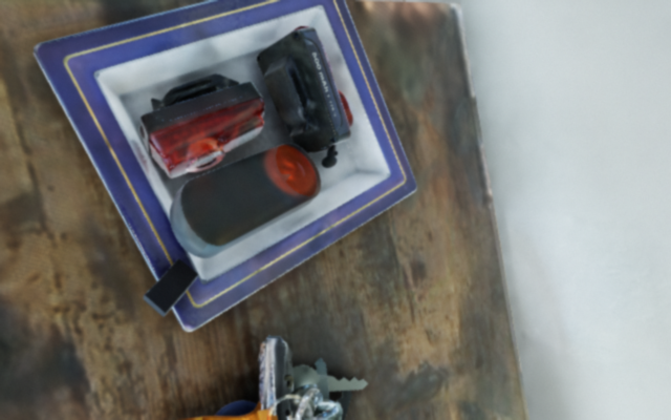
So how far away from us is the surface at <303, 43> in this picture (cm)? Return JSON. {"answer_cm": 22.0}
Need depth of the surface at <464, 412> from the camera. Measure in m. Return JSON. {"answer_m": 0.330}
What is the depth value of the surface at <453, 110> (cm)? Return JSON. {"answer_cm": 33.3}
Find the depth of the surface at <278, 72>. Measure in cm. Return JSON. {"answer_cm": 22.2}
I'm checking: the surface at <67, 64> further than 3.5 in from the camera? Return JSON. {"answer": true}
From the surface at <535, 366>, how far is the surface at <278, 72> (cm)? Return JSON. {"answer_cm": 30.5}
